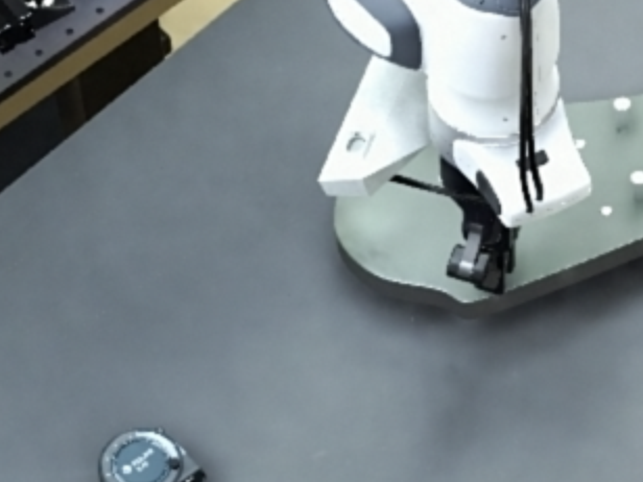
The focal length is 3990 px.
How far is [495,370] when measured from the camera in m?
2.867

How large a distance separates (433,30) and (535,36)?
0.068 meters

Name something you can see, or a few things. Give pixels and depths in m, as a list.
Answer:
- dark blue tape measure [151,460]: 2.803 m

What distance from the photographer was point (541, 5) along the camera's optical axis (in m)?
2.564

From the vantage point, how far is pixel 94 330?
2910 mm

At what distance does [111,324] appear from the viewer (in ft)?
9.554

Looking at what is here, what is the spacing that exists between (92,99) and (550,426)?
0.574m

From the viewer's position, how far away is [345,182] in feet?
8.818

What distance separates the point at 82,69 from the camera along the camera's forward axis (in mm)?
3081

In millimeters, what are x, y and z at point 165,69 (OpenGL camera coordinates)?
(-118, 130, -3043)

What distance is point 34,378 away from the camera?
9.481 feet

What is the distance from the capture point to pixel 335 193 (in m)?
2.703

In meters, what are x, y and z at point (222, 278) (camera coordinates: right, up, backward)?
(-0.073, -0.028, -2.929)
